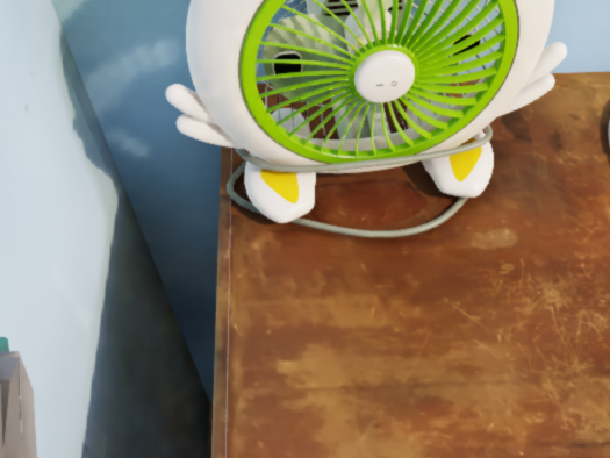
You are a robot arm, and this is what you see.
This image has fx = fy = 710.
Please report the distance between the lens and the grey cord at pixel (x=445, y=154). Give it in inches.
Approximately 21 inches.

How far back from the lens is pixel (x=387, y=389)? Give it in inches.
Approximately 19 inches.

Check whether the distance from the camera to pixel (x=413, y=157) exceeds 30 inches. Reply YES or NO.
NO.

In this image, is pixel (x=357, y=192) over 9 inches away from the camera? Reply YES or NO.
YES.

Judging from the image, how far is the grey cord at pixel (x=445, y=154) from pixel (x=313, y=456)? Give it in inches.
Approximately 9 inches.

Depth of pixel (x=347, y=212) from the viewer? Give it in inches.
Approximately 22 inches.

